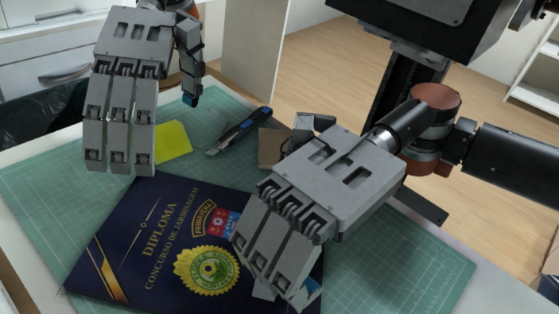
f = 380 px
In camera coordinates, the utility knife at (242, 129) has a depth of 71.7 centimeters.
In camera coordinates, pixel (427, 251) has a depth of 59.7 centimeters.
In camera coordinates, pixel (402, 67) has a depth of 102.6 centimeters.
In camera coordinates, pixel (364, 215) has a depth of 39.7 centimeters.
